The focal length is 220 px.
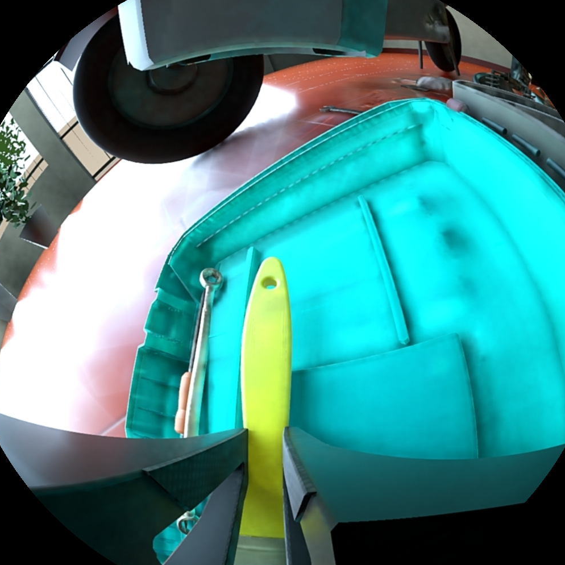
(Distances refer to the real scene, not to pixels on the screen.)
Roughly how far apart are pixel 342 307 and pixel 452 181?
9.5 cm

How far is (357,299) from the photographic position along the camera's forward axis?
9.9 centimetres

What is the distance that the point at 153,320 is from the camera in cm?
15.2

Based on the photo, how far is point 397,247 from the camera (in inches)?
3.82

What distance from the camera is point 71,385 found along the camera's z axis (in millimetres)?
196

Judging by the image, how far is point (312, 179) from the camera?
13.1 cm

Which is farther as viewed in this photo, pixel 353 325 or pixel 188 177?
pixel 188 177

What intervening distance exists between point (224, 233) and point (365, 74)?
1.044 metres

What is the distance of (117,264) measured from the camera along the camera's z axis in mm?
300

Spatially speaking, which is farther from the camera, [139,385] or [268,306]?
[139,385]

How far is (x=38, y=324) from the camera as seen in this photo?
0.387 m

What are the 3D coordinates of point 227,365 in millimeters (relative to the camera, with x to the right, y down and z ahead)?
(-34, 51, 129)

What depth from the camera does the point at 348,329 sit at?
95 mm

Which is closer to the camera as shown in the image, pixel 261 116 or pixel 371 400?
pixel 371 400

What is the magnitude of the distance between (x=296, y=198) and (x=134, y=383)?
17.4cm

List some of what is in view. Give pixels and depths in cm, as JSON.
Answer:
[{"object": "silver box end wrench", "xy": [195, 398], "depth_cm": 12.1}]

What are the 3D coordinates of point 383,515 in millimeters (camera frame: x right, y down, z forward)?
(7, 15, 8)

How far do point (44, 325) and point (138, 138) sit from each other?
54.7 cm
